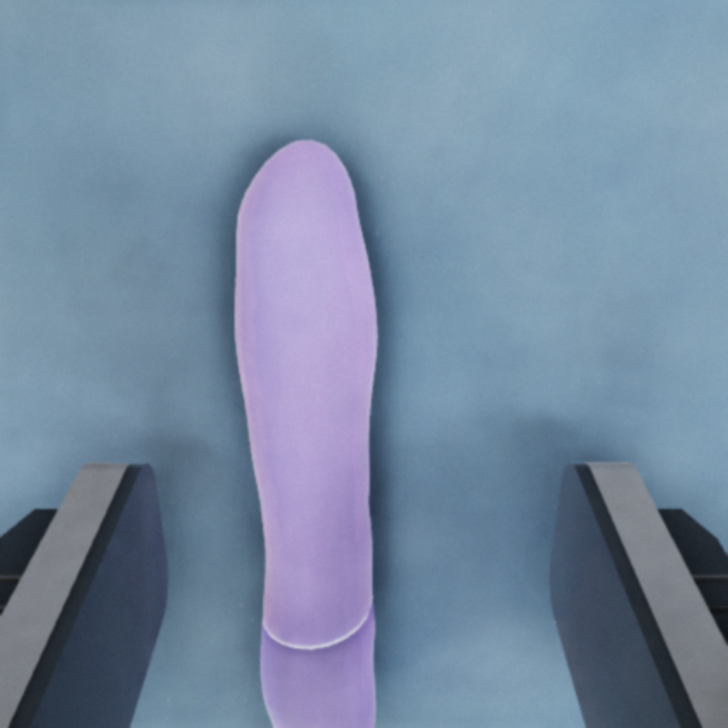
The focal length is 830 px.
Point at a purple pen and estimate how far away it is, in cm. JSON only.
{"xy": [287, 256], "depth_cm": 8.1}
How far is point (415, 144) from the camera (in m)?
0.09
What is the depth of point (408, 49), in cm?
8.5
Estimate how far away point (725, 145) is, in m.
0.09
